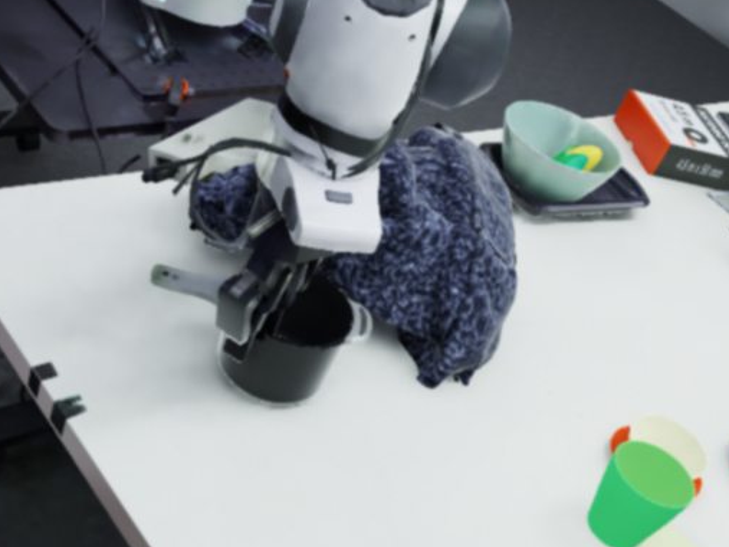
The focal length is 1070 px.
**Question:** The green cup at (629, 503) or the spot at pixel (111, 163), farther from camera?
A. the spot at pixel (111, 163) B. the green cup at (629, 503)
**Answer:** A

**Question:** What's the camera depth reading for the spot at pixel (298, 64)?
A. 0.74 meters B. 1.20 meters C. 0.45 meters D. 0.28 meters
**Answer:** A

**Question:** Estimate the depth separation of the spot at pixel (158, 69) relative to the spot at pixel (314, 252).
A. 0.62 meters B. 0.11 meters C. 0.20 meters D. 0.35 meters
**Answer:** A

**Question:** Length of the straight line joining the spot at pixel (111, 163) and the green cup at (629, 503)?
A. 7.21 meters B. 1.90 meters C. 3.70 meters
**Answer:** B

**Question:** How far does the camera sit from the spot at pixel (183, 98)?
A. 0.93 meters B. 3.22 meters C. 1.40 meters D. 2.13 meters
**Answer:** C

**Question:** i need the depth for the spot at pixel (72, 82)
A. 1.38 meters B. 3.77 meters C. 2.28 meters D. 0.83 meters
**Answer:** A

